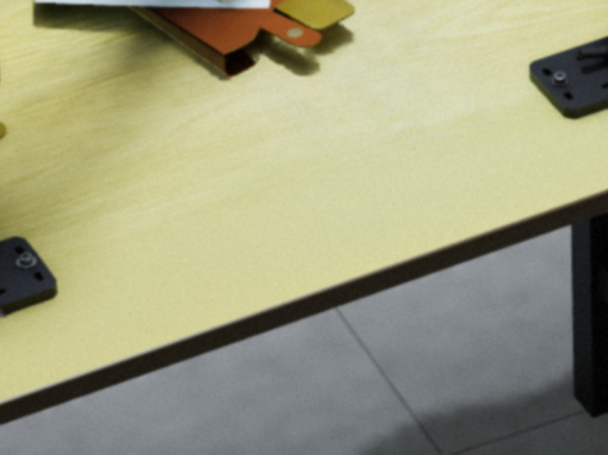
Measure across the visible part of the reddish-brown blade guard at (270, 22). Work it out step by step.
True span ≈ 13.9 cm
Edge pixels: (178, 41), (354, 5)
Span in pixels = √((354 − 178)² + (41 − 5)²) = 180 px
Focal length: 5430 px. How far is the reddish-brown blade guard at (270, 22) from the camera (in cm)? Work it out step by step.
Depth = focal length × true span / span in pixels = 5430 × 13.9 / 180 = 419.3 cm
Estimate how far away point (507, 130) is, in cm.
410.8
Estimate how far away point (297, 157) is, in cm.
408.7
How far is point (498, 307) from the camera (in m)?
5.103
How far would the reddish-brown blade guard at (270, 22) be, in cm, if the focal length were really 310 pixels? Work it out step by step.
Depth = focal length × true span / span in pixels = 310 × 13.9 / 180 = 23.9 cm
